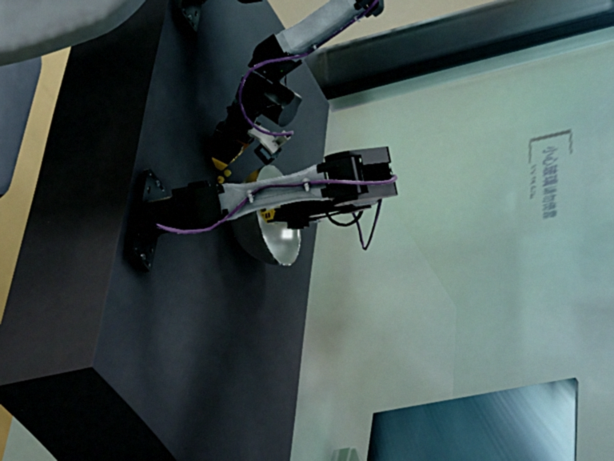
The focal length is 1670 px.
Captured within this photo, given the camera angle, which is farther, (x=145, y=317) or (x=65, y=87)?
(x=65, y=87)

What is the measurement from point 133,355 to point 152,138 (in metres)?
0.46

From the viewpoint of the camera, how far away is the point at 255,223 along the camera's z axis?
3340mm

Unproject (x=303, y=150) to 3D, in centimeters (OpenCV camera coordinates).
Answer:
(-0.8, -18.4, 387.3)

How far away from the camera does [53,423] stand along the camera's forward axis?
2.98 metres

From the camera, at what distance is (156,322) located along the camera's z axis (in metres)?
3.06

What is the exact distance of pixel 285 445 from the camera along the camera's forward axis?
3.45 metres

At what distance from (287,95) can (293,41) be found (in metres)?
0.11

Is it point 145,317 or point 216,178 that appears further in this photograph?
point 216,178

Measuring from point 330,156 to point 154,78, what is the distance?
0.45 meters

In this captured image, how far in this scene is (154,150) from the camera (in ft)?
10.47

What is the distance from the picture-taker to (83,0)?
2789 mm

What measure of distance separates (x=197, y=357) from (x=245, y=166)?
21.37 inches

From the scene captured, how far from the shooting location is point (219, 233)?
3376 mm

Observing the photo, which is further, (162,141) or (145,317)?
(162,141)

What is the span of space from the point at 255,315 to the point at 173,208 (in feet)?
1.62

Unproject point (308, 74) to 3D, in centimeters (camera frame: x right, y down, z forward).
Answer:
(0.3, -37.1, 399.9)

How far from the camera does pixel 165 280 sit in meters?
3.12

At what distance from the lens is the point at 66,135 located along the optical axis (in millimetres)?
3248

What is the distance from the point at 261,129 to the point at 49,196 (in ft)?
1.42

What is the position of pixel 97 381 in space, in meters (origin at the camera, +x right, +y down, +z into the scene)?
(-0.358, 0.257, 2.854)

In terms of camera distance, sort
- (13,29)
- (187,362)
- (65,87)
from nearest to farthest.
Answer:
(13,29) → (187,362) → (65,87)

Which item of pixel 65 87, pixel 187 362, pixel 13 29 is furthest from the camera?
pixel 65 87
